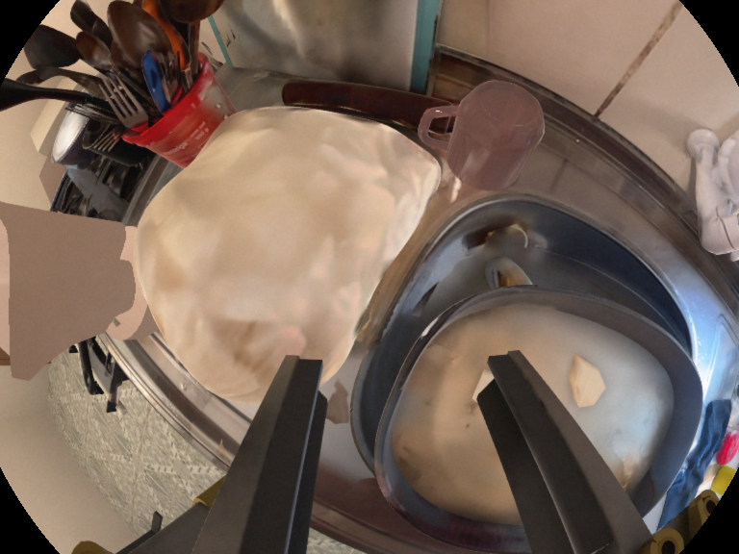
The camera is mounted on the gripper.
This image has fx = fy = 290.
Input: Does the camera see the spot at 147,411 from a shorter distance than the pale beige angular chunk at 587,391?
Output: no
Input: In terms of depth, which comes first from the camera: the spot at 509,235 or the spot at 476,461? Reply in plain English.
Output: From the camera's viewpoint, the closer of the spot at 509,235 and the spot at 476,461 is the spot at 476,461.
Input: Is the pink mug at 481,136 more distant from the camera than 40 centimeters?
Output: no
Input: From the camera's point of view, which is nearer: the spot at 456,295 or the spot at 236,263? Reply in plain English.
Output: The spot at 456,295 and the spot at 236,263 differ in depth, and the closer of them is the spot at 236,263.
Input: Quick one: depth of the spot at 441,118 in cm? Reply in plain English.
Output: From where the picture was taken, the spot at 441,118 is about 23.4 centimeters away.
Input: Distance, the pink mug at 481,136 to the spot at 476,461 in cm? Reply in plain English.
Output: The distance of the pink mug at 481,136 from the spot at 476,461 is about 28.2 centimeters.
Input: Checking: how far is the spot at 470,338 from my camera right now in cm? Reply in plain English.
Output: From where the picture was taken, the spot at 470,338 is about 23.5 centimeters away.
